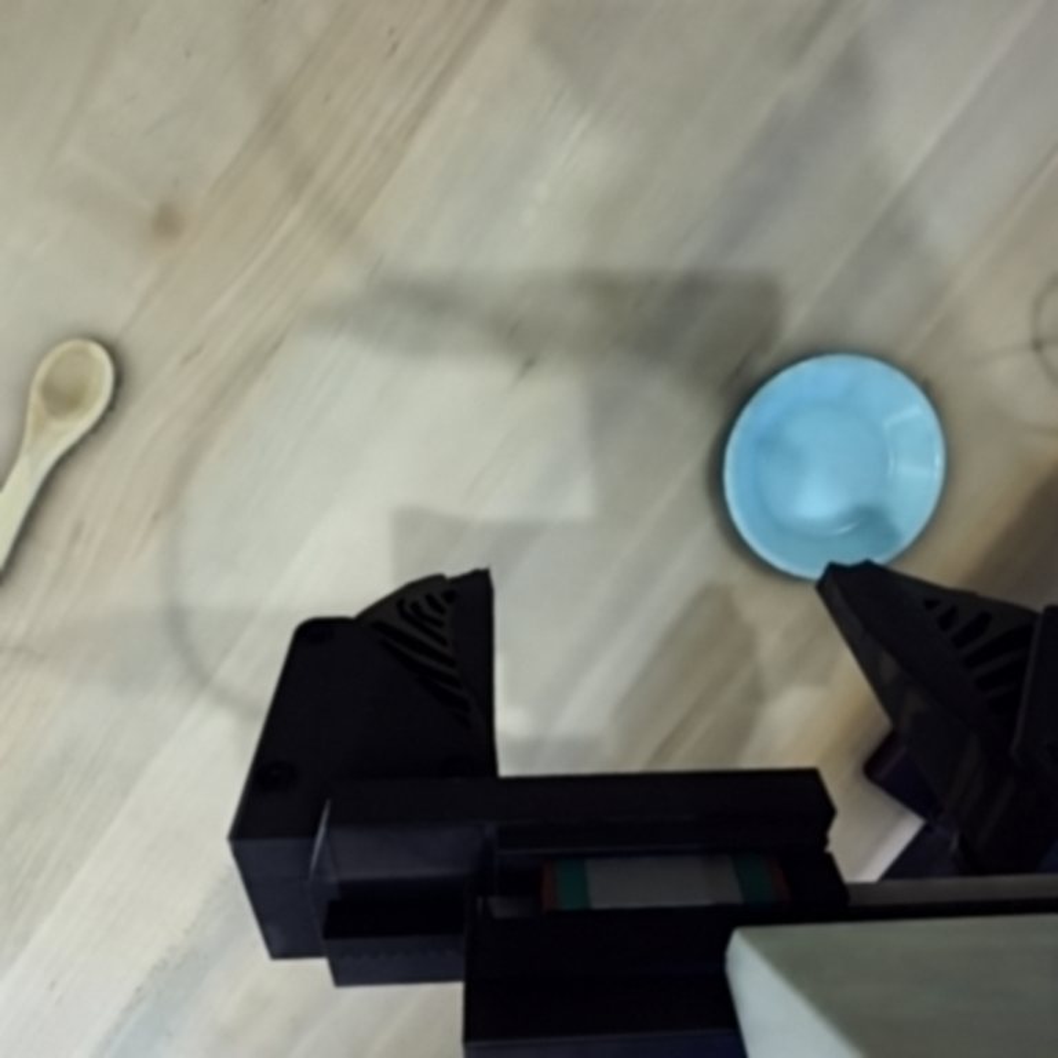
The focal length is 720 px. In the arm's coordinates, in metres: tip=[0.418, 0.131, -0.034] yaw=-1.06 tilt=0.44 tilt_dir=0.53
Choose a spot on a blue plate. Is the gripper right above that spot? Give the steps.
Blue plate: pixel (853, 429)
Spot straight below the gripper: (618, 526)
Gap right in the picture ≈ 0.084 m
Gap up in the picture ≈ 0.035 m
Picture right, in the arm's axes = (cos(yaw), sin(yaw)) = (cos(-1.06), sin(-1.06)) = (0.489, -0.872)
Picture up, in the arm's axes = (-sin(yaw), cos(yaw)) = (0.872, 0.489)
Move = gap right × picture right + gap up × picture up = 0.084 × (0.489, -0.872) + 0.035 × (0.872, 0.489) = (0.072, -0.056) m
Goal = tip + move = (0.418, 0.131) + (0.072, -0.056) = (0.490, 0.075) m
Distance to move = √(0.072² + (-0.056)²) = 0.091 m
Lined up (within 0.02 m)? 0.091 ≥ 0.02, so no
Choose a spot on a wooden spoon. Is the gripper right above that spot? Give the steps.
Wooden spoon: pixel (80, 394)
Spot straight below the gripper: (618, 526)
Gap right in the picture ≈ -0.188 m
Gap up in the picture ≈ 0.048 m
Picture right, in the arm's axes = (cos(yaw), sin(yaw)) = (cos(-1.06), sin(-1.06)) = (0.489, -0.872)
Picture up, in the arm's axes = (-sin(yaw), cos(yaw)) = (0.872, 0.489)
Move = gap right × picture right + gap up × picture up = -0.188 × (0.489, -0.872) + 0.048 × (0.872, 0.489) = (-0.050, 0.187) m
Goal = tip + move = (0.418, 0.131) + (-0.050, 0.187) = (0.368, 0.318) m
Distance to move = √((-0.050)² + 0.187²) = 0.194 m
Lined up (within 0.02 m)? 0.194 ≥ 0.02, so no
